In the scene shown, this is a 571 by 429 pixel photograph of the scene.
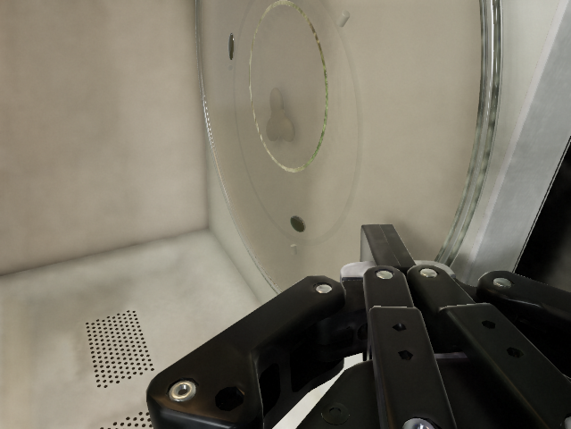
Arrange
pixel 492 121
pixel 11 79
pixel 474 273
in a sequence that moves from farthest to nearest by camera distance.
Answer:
1. pixel 11 79
2. pixel 474 273
3. pixel 492 121

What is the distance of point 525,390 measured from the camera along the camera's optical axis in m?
0.074

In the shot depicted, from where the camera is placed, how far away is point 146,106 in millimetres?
340

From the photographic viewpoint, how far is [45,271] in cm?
35.8

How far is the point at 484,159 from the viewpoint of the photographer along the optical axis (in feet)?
0.398

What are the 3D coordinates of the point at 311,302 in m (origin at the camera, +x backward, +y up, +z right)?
(-0.109, -0.023, 0.007)

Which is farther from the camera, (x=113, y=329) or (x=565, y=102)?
(x=113, y=329)

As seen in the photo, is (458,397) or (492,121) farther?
(492,121)

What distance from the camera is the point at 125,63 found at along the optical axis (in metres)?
0.317

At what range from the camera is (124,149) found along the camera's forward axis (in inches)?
13.69

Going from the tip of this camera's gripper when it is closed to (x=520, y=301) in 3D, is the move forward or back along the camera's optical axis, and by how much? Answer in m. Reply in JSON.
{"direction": "back", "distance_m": 0.060}

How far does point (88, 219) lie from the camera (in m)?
0.362

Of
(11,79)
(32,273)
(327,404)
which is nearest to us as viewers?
(327,404)

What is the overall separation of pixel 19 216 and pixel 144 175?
0.100m

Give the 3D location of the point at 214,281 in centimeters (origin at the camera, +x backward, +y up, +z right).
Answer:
(-35.9, -5.7, -6.0)

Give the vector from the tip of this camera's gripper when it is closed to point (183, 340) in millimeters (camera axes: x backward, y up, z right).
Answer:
(-150, -81, -112)

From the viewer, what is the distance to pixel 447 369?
89 mm

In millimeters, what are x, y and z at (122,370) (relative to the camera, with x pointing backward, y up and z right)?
(-291, -108, -113)

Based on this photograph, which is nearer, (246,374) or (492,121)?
(246,374)

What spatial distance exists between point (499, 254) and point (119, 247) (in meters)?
0.332

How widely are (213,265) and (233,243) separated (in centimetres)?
2.9

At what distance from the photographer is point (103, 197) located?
0.359 m

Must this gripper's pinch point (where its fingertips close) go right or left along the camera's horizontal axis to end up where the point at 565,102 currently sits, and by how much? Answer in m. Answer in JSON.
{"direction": "right", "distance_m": 0.045}

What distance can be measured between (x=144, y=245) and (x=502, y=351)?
35.9 centimetres

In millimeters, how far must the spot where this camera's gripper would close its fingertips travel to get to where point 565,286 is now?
78

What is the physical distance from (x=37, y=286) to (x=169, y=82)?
19.9 centimetres

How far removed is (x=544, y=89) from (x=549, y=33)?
15mm
